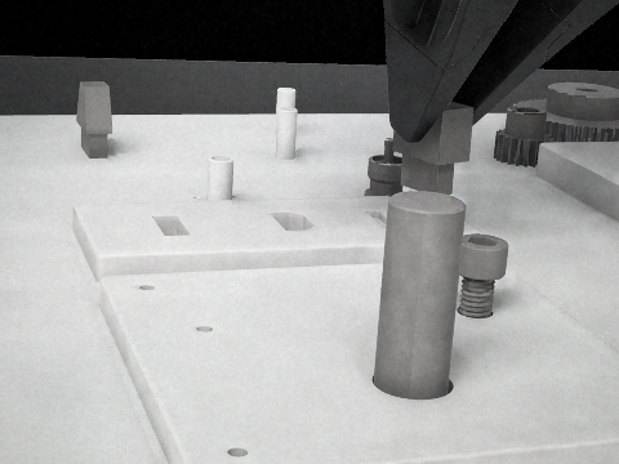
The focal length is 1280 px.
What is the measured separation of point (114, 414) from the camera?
0.890ft

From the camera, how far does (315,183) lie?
45.9 cm

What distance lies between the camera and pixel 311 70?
71.5 cm

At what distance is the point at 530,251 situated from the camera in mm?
397

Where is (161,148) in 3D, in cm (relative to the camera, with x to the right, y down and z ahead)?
(-5.7, -3.2, 49.4)

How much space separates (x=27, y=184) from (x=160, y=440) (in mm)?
199

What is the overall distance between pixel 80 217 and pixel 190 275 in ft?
0.191

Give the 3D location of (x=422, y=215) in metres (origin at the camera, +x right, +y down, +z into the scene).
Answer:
(0.022, -0.003, 0.255)

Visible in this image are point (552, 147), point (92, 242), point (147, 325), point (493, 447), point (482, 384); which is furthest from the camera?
point (552, 147)

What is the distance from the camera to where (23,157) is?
0.469 m

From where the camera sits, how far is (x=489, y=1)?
0.320 metres

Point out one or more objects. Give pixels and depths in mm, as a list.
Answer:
- small grey gear (525, 141): 501 mm
- small grey block (94, 141): 472 mm
- grey cylinder peg (422, 311): 261 mm
- small grey fastener (477, 276): 308 mm

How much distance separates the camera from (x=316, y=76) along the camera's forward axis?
0.697 metres

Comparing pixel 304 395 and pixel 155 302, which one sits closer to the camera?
pixel 304 395

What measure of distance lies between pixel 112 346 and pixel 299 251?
0.072 metres

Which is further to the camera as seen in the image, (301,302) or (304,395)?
(301,302)

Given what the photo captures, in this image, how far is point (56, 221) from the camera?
0.398 meters

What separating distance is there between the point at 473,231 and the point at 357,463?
0.158 meters
